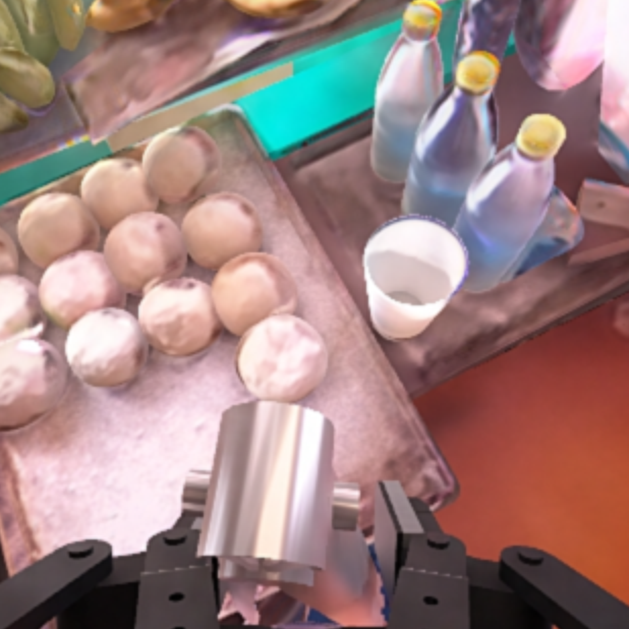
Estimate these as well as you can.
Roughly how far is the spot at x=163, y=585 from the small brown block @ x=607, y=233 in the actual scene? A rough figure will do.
21 inches.
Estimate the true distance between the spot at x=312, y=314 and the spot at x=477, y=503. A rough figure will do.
10 inches.
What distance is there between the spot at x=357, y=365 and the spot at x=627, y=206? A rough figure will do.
12 inches.
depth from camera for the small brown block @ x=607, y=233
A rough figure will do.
20 inches.
